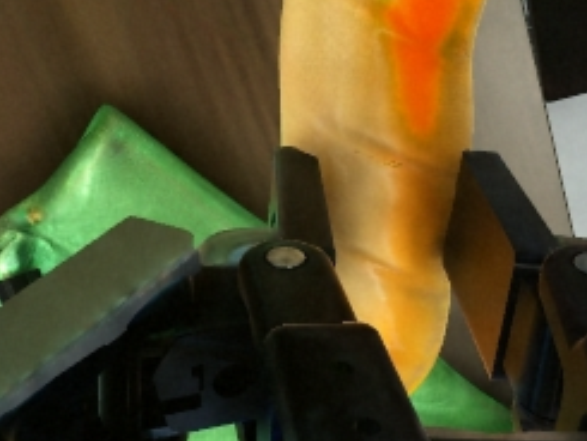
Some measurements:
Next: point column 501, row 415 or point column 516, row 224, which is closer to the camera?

Point column 516, row 224.

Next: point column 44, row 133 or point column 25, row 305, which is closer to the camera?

Point column 25, row 305.

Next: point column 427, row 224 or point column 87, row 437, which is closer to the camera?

Point column 87, row 437.

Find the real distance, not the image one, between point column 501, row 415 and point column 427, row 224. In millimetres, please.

139 millimetres.

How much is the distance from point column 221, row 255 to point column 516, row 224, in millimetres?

43 millimetres.

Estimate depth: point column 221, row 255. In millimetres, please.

136 millimetres.

